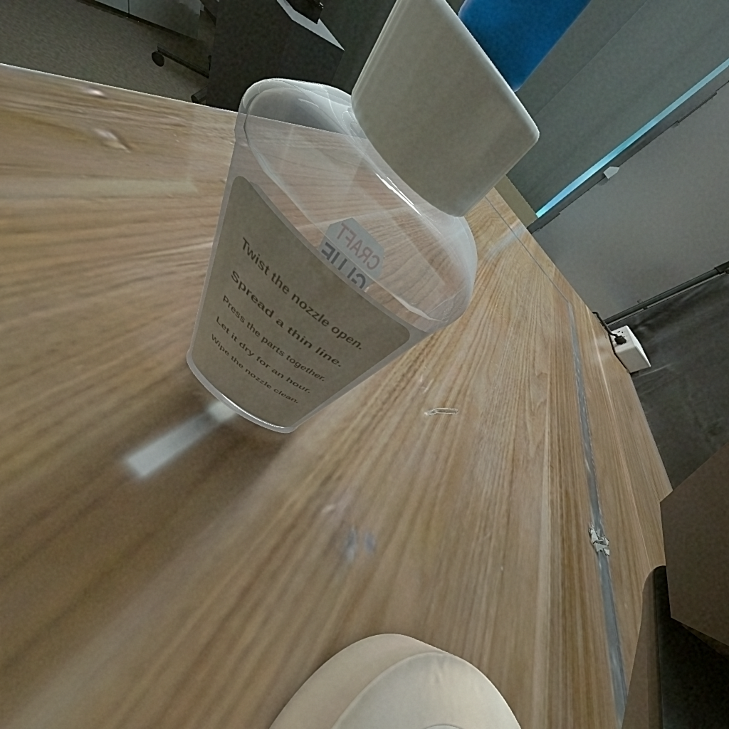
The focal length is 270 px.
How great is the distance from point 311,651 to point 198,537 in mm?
55

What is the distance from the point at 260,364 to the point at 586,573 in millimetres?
286

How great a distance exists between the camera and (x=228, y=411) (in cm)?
11.1

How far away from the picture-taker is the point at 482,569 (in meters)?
0.150

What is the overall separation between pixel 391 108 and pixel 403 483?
148mm

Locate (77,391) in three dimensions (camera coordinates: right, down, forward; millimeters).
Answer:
(-93, 9, 87)

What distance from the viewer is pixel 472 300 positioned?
0.315 metres

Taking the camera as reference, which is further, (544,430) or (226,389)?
(544,430)

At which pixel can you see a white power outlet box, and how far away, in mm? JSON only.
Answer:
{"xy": [631, 347], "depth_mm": 696}

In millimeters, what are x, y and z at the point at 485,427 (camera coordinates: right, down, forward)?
(97, 50, 214)

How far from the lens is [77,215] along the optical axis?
0.362ft

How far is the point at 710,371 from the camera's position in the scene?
0.577 m

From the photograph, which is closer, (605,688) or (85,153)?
(85,153)

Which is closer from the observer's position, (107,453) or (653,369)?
(107,453)

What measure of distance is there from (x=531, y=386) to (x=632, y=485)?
0.217 meters

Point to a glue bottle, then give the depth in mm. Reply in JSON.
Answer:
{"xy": [367, 247], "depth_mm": 45}

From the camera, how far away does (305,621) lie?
0.312ft

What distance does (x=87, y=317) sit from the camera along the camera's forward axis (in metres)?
0.097

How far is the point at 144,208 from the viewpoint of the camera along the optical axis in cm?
12.9
